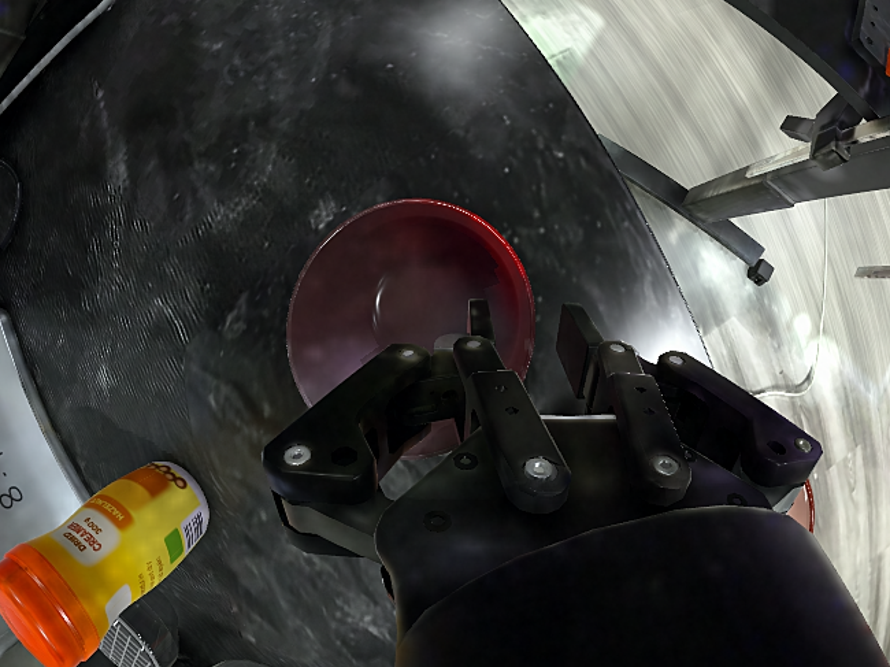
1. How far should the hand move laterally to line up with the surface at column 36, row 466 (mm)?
Left 414 millimetres
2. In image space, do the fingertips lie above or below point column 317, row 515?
Above
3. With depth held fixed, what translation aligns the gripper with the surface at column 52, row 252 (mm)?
Left 371 millimetres, up 30 millimetres
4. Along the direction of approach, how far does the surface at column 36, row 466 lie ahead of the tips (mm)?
31 millimetres
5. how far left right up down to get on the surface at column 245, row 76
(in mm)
Left 157 millimetres, up 123 millimetres
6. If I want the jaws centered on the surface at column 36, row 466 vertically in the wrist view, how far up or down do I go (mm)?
Down 138 millimetres
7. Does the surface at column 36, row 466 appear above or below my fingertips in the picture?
Below
